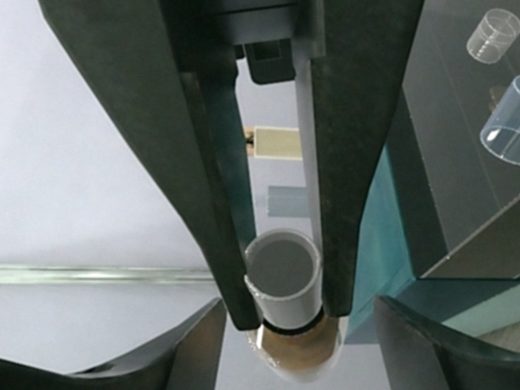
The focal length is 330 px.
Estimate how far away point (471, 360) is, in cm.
6.9
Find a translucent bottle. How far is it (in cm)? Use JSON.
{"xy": [279, 207], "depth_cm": 41.0}
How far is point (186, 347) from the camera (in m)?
0.096
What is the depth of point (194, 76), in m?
0.061
